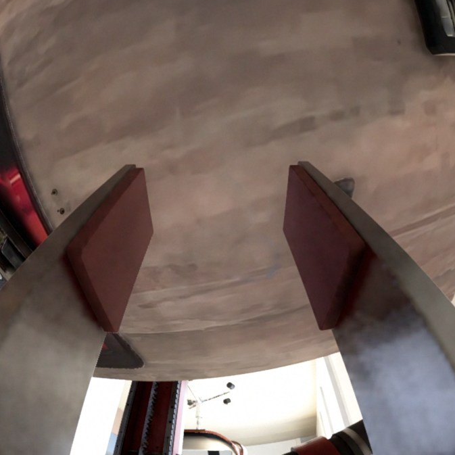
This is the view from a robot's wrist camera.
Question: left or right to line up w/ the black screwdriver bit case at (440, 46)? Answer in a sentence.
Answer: The black screwdriver bit case at (440, 46) is positioned to the gripper's right.

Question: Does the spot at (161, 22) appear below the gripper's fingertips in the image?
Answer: No.

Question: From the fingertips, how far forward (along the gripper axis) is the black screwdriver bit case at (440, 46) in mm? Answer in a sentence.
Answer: In the pointing direction, the distance still to close between the jaws and the black screwdriver bit case at (440, 46) is 46 mm.

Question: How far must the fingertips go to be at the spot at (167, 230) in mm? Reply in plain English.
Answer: Straight-line range from the fingertips to the spot at (167, 230): 77 mm.

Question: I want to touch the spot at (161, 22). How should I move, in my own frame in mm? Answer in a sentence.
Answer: Using the gripper's own axes, the move from the fingertips to the spot at (161, 22) is 28 mm left, 69 mm up and 62 mm forward.

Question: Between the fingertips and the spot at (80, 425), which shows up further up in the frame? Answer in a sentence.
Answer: In the frame, the fingertips appear further up.

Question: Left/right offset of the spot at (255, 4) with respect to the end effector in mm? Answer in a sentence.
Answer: In the left-right direction, the spot at (255, 4) is displaced from the claw by 19 mm right.

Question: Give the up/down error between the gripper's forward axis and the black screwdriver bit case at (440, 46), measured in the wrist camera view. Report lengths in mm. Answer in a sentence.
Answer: On the wrist cam picture, the black screwdriver bit case at (440, 46) is away from where the fingers aim, vertically, by 74 mm up.

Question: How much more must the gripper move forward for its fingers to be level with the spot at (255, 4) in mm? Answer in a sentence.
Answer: To be level with the spot at (255, 4), the gripper must still advance 62 mm.

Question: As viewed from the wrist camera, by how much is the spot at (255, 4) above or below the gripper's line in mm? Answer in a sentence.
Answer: In tool coordinates, the vertical delta from the gripper's pointing axis to the spot at (255, 4) is 78 mm up.

